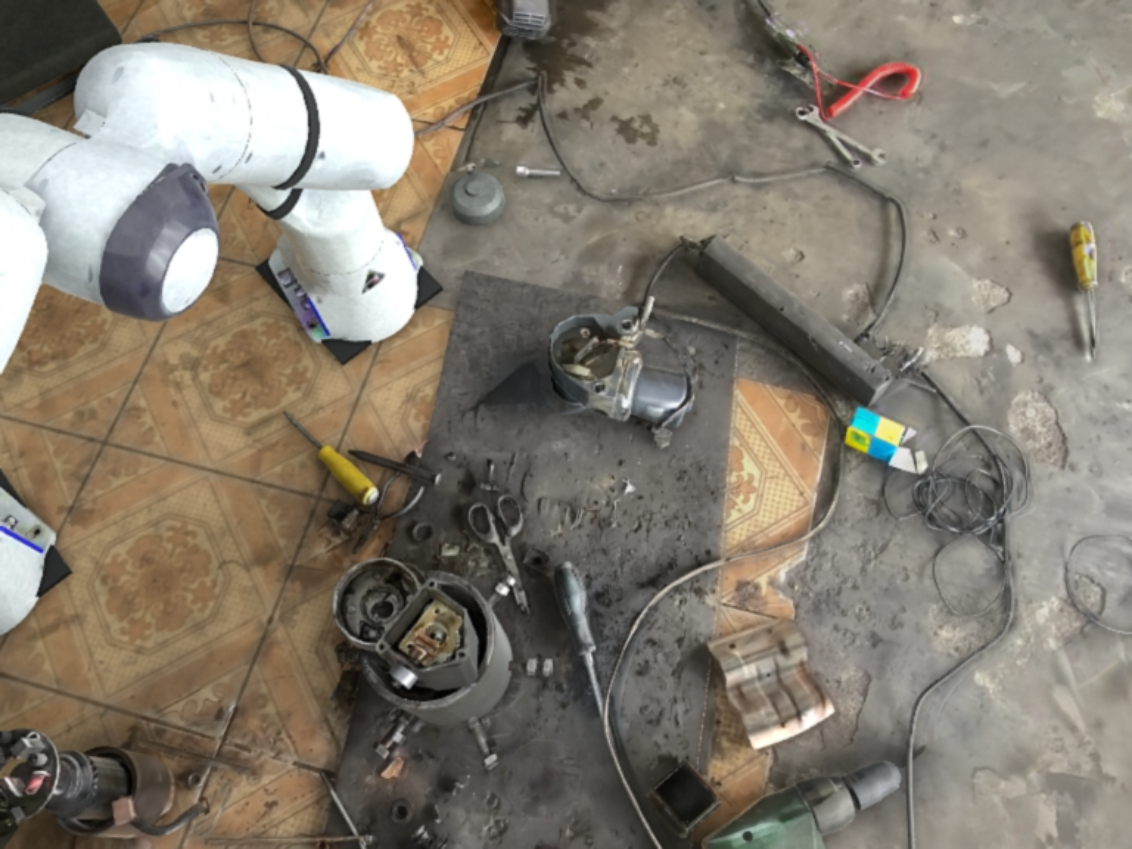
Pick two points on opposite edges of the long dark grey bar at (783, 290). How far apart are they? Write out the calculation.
Actual span ≈ 29.5 cm
Endpoints: (715, 234), (891, 379)
Span in the image = √((891 - 715)² + (379 - 234)²) = 228 px
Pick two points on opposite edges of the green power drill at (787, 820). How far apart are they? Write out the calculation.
Actual span ≈ 19.8 cm
Endpoints: (701, 842), (884, 796)
Span in the image = √((884 - 701)² + (842 - 796)²) = 189 px
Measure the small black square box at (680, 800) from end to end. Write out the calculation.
Actual span ≈ 5.7 cm
Endpoints: (661, 817), (704, 780)
Span in the image = √((704 - 661)² + (817 - 780)²) = 57 px
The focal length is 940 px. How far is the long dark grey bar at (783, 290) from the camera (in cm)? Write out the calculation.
Depth = focal length · actual span / span in the image = 940 · 29.5 / 228 = 121.6 cm
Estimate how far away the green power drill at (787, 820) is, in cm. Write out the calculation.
Depth = focal length · actual span / span in the image = 940 · 19.8 / 189 = 98.5 cm
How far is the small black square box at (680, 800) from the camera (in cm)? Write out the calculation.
Depth = focal length · actual span / span in the image = 940 · 5.7 / 57 = 94.0 cm
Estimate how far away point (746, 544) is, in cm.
112.8
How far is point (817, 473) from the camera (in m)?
1.161
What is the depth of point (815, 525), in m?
1.135
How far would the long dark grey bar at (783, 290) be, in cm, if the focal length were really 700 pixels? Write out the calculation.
Depth = focal length · actual span / span in the image = 700 · 29.5 / 228 = 90.6 cm
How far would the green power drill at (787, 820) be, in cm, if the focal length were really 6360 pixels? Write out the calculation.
Depth = focal length · actual span / span in the image = 6360 · 19.8 / 189 = 666.3 cm
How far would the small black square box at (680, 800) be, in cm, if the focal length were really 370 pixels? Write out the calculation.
Depth = focal length · actual span / span in the image = 370 · 5.7 / 57 = 37.0 cm
